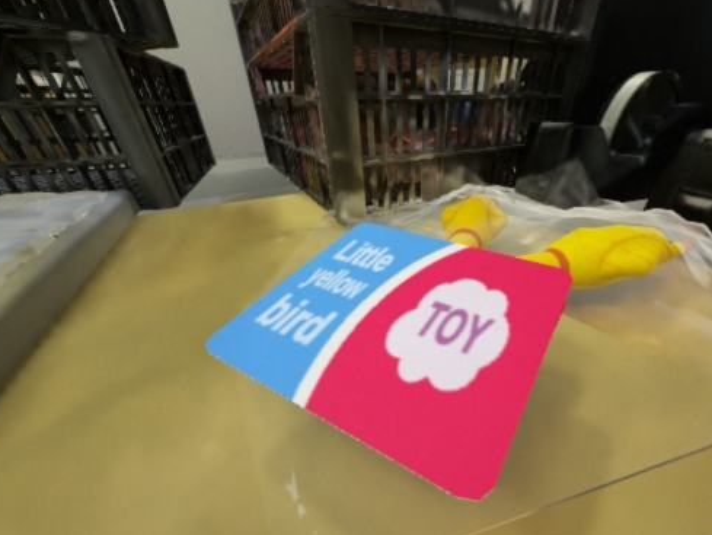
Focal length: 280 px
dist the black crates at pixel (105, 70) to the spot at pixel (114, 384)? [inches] Between the black crates at pixel (105, 70) and the spot at pixel (114, 384), the distance is 10.8 in.
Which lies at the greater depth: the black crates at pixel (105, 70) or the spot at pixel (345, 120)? Between the black crates at pixel (105, 70) and the spot at pixel (345, 120), the object deeper in the scene is the black crates at pixel (105, 70).
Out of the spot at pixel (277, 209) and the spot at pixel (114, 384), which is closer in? Looking at the spot at pixel (277, 209) and the spot at pixel (114, 384), the camera sits closer to the spot at pixel (114, 384).
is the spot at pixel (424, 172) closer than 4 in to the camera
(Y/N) N
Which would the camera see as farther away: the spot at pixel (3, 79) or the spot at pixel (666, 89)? Checking the spot at pixel (3, 79) against the spot at pixel (666, 89), the farther from the camera turns out to be the spot at pixel (3, 79).
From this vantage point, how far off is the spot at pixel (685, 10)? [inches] The distance between the lens and the spot at pixel (685, 10) is 9.5 in.
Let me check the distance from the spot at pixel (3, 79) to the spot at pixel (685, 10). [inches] The straight-line distance between the spot at pixel (3, 79) and the spot at pixel (685, 10) is 23.3 in.
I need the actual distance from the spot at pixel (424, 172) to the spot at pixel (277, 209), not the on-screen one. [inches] The direct distance between the spot at pixel (424, 172) and the spot at pixel (277, 209) works out to 5.9 in.
